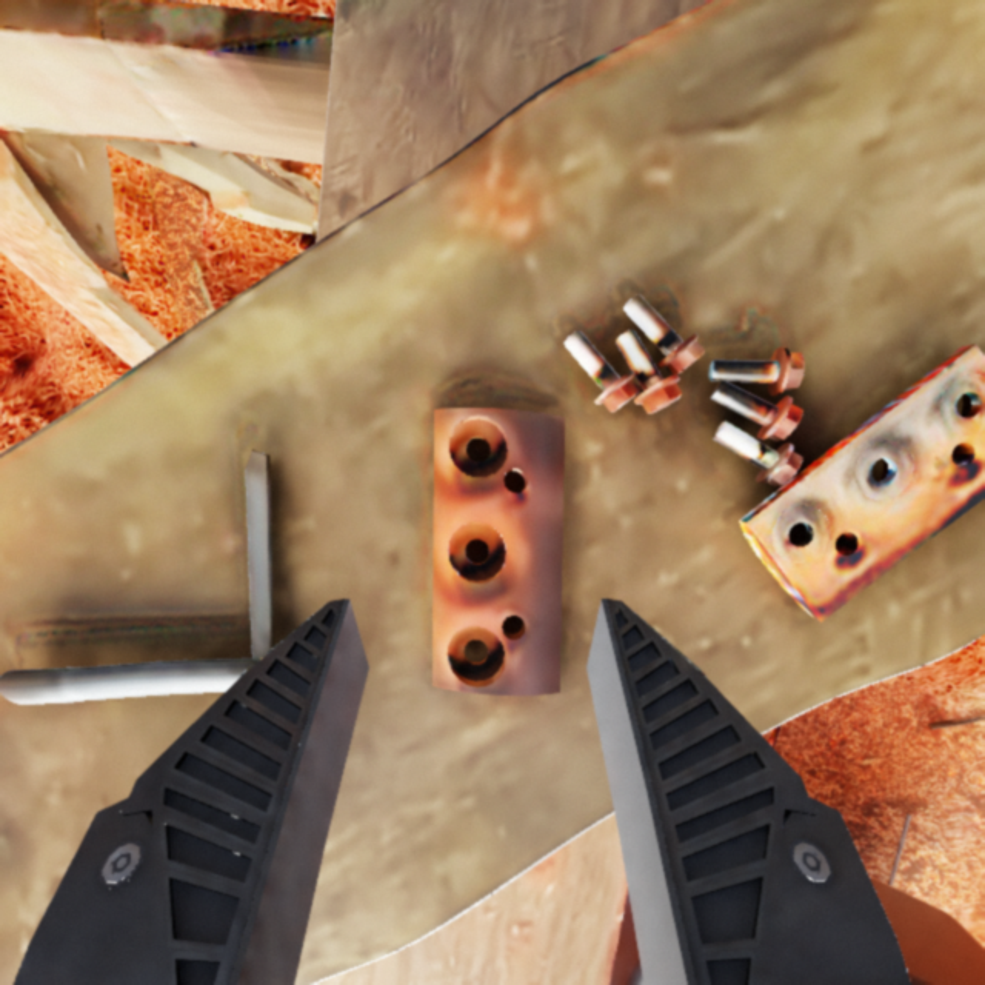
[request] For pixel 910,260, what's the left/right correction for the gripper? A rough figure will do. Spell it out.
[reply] twelve centimetres right
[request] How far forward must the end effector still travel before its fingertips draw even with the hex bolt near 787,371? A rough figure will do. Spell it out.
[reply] four centimetres
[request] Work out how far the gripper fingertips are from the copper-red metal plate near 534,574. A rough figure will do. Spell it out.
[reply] two centimetres
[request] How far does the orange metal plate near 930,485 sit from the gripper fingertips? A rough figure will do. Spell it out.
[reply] twelve centimetres
